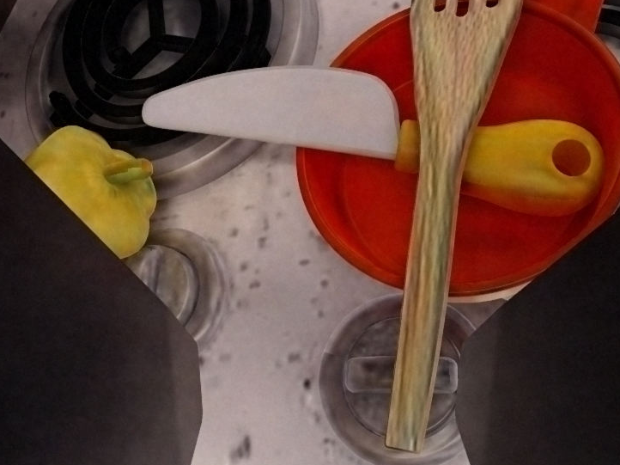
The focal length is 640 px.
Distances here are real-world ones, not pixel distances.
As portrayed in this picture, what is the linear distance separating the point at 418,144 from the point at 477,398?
11.1cm

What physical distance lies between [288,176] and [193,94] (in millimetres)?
60

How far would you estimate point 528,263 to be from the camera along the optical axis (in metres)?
0.180

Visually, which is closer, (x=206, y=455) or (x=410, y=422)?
(x=410, y=422)

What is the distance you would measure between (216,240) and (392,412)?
0.369ft

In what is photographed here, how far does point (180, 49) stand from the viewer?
265mm

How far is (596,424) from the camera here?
46mm

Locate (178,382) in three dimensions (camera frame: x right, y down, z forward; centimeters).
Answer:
(-1.4, 1.6, 7.0)

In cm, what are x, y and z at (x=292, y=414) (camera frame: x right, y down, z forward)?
(-0.6, 5.9, 20.9)

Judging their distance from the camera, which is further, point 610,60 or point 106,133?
point 106,133

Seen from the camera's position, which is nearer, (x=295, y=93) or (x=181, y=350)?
(x=181, y=350)

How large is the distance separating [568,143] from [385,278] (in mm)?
62

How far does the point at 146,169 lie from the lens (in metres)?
0.214

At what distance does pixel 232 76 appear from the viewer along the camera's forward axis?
191 mm

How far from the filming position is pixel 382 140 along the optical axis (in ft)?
0.597

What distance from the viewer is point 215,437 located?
21.4 cm

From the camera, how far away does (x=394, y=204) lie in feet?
0.652
